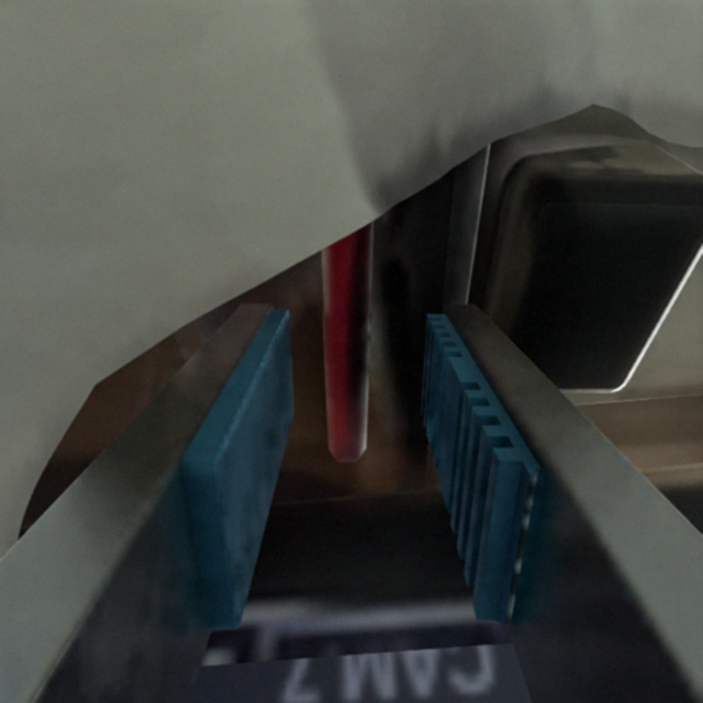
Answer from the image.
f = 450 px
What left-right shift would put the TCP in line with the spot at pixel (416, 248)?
Right by 1cm.
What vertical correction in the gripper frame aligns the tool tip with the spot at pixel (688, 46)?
Up by 5cm.
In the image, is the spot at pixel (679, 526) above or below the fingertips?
Below.
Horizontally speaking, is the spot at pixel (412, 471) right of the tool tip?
Yes.
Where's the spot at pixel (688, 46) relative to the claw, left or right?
Right.
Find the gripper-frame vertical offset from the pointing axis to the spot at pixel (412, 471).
Down by 5cm.
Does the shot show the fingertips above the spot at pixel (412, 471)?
Yes.
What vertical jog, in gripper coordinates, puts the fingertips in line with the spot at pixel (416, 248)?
Up by 2cm.
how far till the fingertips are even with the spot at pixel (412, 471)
4cm.
